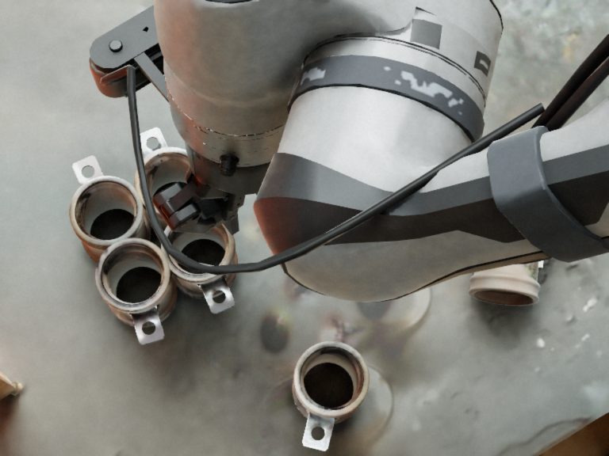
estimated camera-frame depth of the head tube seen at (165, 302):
917 mm
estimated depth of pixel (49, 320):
942 mm
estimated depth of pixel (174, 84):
630 mm
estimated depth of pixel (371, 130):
531 mm
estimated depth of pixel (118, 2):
1019 mm
